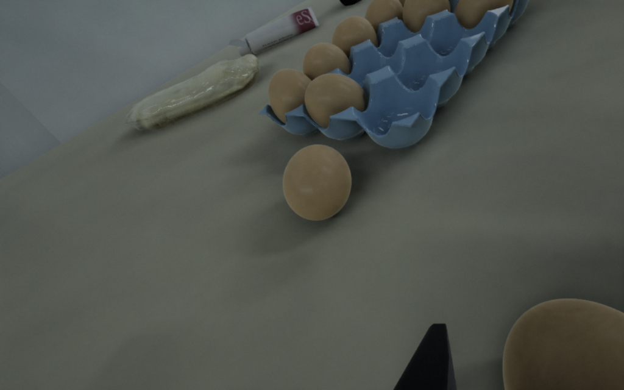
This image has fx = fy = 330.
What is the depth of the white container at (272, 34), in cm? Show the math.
Actual size ≈ 12.4 cm
Edge pixels: (248, 45), (315, 15)
Apparent size = √((315 - 248)² + (45 - 15)²) = 73 px
Distance from the camera = focal length · actual size / apparent size = 330 · 12.4 / 73 = 56.1 cm
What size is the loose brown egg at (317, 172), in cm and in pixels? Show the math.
Actual size ≈ 4.4 cm
Edge pixels: (317, 144), (317, 220)
Apparent size = 220 - 144 = 76 px
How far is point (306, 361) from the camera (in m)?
0.137
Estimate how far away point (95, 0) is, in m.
0.577
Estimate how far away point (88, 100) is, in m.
0.616
